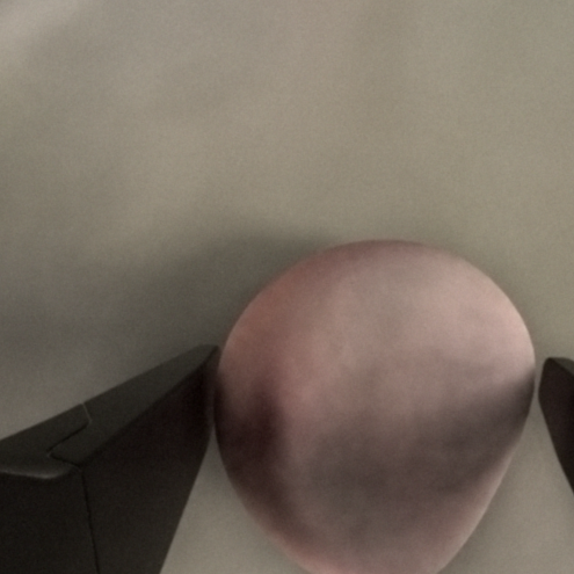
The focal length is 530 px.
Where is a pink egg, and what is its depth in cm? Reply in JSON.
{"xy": [338, 455], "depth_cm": 8.2}
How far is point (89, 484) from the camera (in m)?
0.062
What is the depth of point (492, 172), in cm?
15.1
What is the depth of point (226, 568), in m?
0.125
